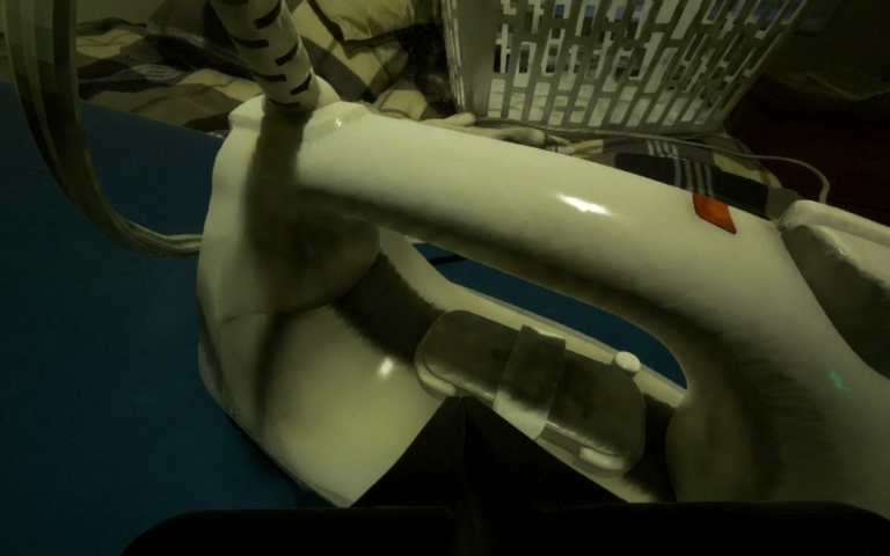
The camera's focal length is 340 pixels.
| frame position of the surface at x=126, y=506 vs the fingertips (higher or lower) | lower |
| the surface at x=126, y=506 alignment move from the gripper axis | 12 centimeters to the left; 5 centimeters down |
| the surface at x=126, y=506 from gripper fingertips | 13 centimeters |
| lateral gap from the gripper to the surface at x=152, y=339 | 15 centimeters to the left |
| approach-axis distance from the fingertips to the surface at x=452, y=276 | 13 centimeters |
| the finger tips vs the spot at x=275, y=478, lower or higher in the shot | higher |
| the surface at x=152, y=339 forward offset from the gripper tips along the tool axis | 8 centimeters |
